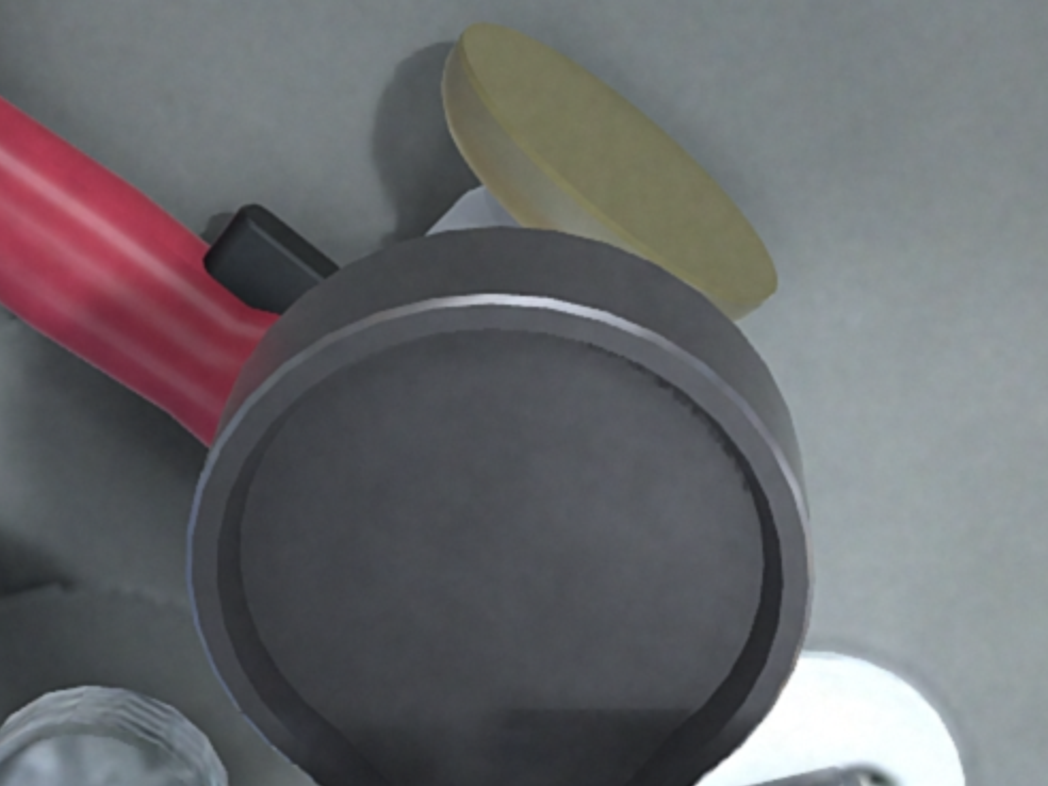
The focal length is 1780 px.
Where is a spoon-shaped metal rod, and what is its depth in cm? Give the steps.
Position in the image: (493, 644)
Endpoints: (200, 474), (733, 753)
Span in the image = √((733 − 200)² + (753 − 474)²) = 602 px
Actual span ≈ 5.4 cm
Depth = focal length × actual span ÷ span in the image = 1780 × 5.4 ÷ 602 = 16.0 cm
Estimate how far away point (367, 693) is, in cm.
16.3
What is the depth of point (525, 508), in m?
0.155
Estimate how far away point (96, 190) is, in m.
0.325
